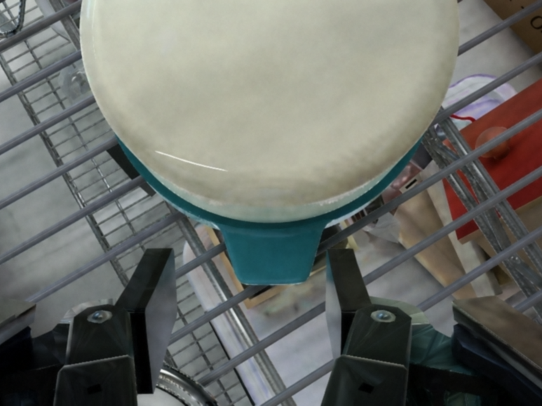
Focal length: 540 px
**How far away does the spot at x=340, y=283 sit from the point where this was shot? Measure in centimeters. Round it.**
It's roughly 13 centimeters from the lens.

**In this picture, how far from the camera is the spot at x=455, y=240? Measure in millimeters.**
It's roughly 507 millimeters from the lens.

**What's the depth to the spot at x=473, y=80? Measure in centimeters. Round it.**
67 centimeters.

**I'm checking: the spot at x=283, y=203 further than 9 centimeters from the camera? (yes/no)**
yes

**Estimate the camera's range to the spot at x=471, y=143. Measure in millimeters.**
It's roughly 450 millimeters from the lens.

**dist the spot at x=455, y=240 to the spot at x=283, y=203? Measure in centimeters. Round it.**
They're about 39 centimeters apart.

